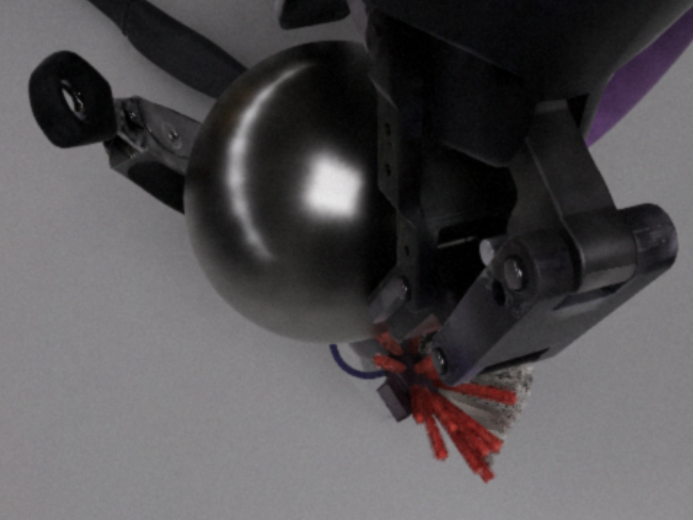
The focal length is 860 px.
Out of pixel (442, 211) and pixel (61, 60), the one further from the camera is pixel (61, 60).
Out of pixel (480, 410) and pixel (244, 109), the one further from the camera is pixel (480, 410).
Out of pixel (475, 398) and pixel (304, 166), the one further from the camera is pixel (475, 398).
